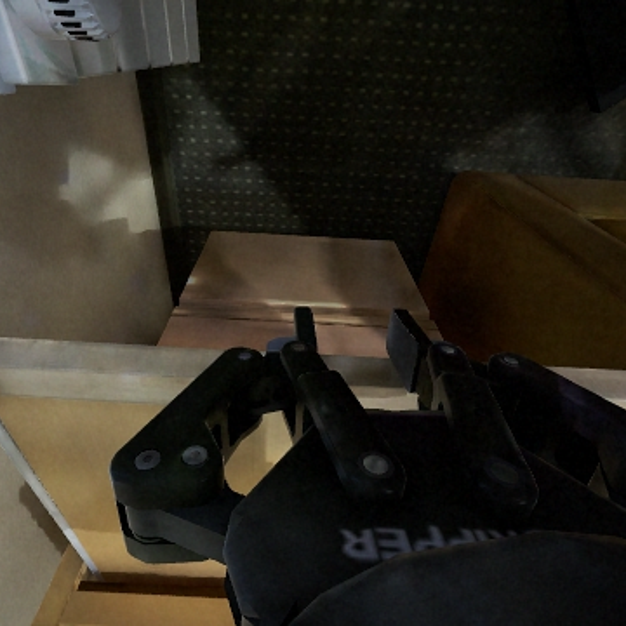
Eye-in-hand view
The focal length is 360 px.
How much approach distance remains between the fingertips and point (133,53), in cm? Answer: Point (133,53) is 21.8 cm ahead.
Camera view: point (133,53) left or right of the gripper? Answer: Left, as far as I can tell.
